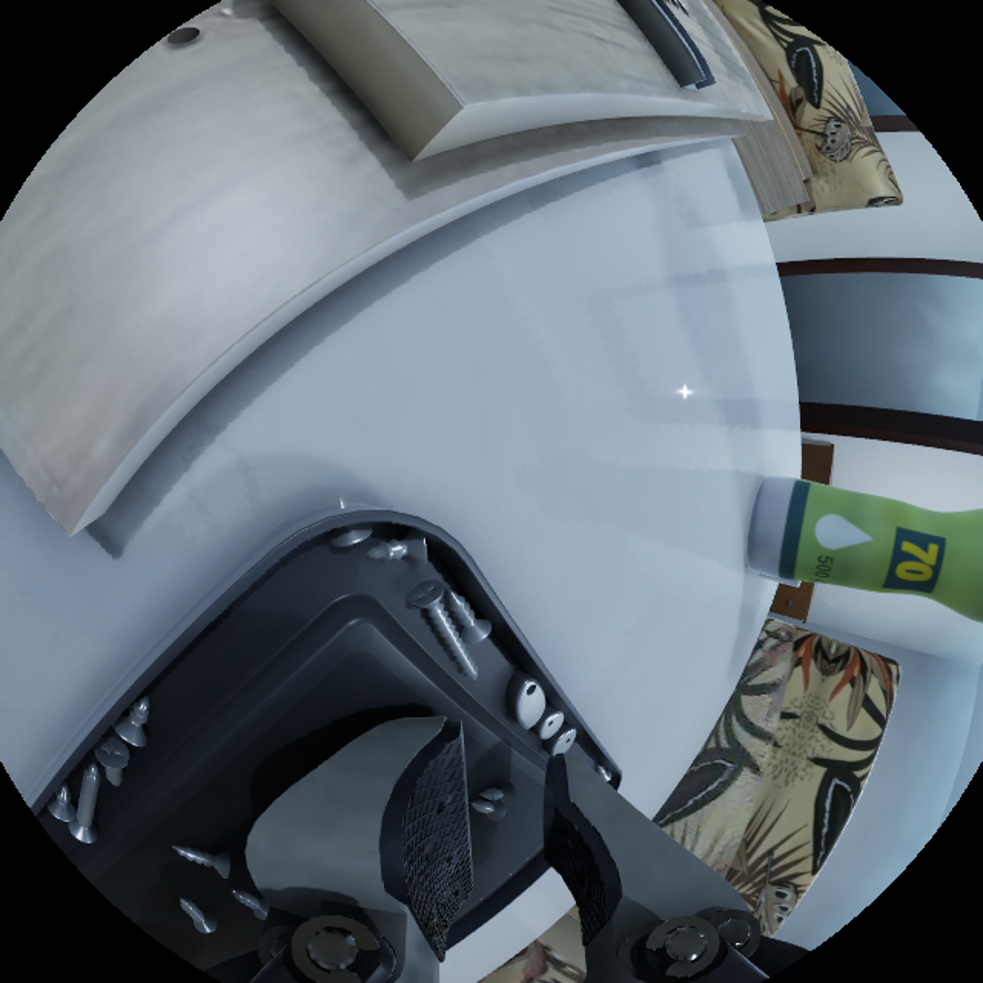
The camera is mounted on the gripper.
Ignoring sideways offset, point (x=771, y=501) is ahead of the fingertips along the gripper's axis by 5 in.
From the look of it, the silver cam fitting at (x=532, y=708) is 3 in from the camera.
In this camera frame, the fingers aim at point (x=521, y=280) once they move up.
